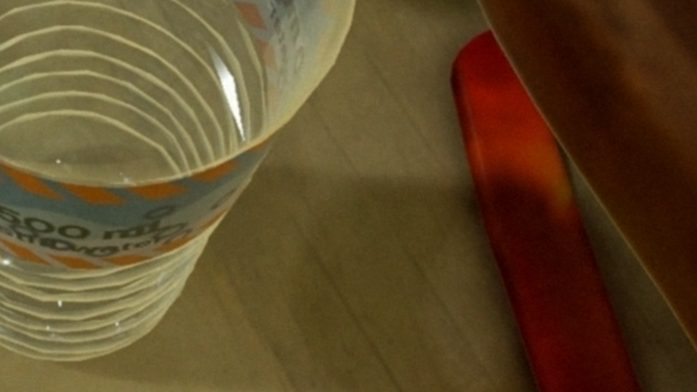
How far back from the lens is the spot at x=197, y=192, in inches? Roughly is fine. around 5 in
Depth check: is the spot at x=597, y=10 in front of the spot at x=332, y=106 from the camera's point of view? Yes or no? yes
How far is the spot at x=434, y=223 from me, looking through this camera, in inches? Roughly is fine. around 11 in
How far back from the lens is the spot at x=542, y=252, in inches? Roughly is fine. around 11 in
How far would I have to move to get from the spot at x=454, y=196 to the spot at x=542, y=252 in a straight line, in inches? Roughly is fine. around 1 in
